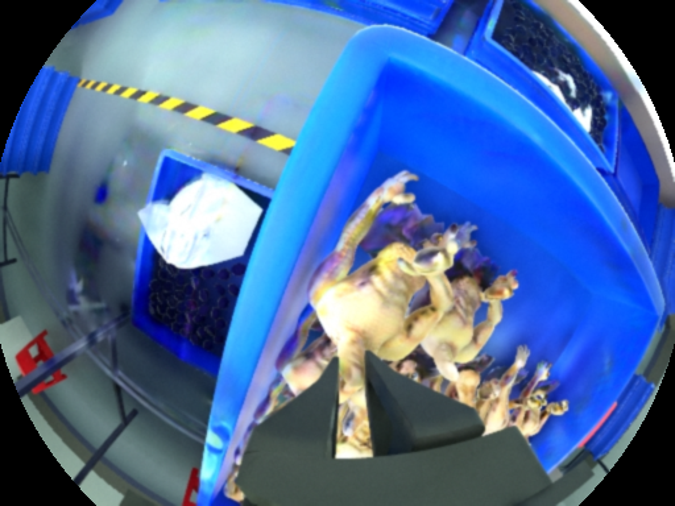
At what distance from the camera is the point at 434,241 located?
106 millimetres

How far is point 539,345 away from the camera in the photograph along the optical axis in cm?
23.0

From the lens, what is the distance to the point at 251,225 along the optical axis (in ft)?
1.953

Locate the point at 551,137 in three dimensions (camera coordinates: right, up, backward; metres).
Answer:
(0.110, 0.059, -0.078)

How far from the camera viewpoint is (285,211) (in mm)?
95

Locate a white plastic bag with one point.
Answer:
(219, 235)

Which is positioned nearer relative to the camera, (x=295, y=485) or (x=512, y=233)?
(x=295, y=485)

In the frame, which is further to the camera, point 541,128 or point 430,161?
point 430,161

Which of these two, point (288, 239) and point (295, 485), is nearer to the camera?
point (295, 485)

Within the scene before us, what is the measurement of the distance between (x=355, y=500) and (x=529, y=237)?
27.9cm

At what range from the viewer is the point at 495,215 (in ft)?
0.679

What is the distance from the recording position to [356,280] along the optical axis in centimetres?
13.3

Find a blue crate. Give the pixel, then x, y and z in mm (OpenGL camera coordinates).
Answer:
[206,360], at (-468, -383, -711)

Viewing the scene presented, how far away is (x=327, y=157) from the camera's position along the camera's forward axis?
9.0cm

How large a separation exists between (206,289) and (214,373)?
296mm

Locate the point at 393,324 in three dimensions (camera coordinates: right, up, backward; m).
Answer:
(0.031, -0.040, -0.127)

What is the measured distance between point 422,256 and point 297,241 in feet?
0.181

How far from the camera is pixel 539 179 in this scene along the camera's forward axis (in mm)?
107

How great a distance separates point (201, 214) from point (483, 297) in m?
0.651
